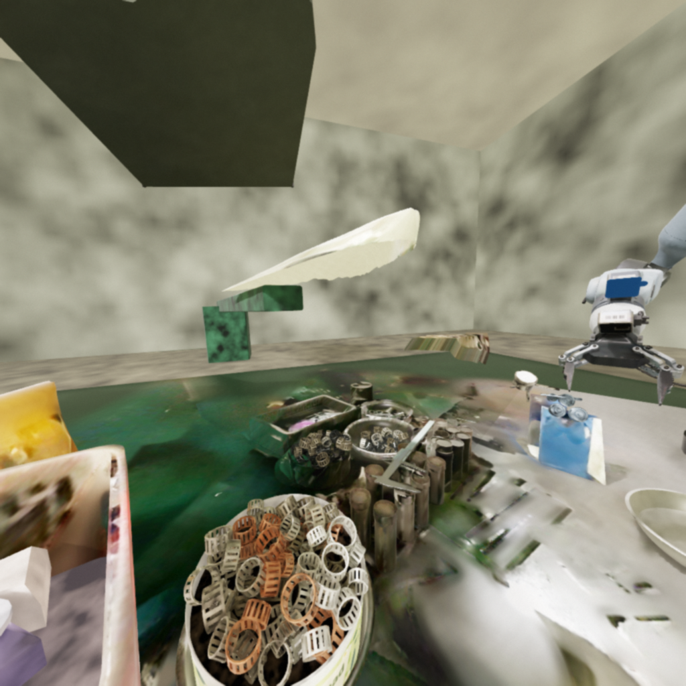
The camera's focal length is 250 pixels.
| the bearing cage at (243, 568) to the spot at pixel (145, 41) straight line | 0.819m |
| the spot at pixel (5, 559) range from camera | 0.211m |
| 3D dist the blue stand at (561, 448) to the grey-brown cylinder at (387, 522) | 0.571m |
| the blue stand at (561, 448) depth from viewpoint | 0.666m |
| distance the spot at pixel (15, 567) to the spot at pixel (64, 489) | 0.057m |
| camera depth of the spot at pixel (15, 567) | 0.204m |
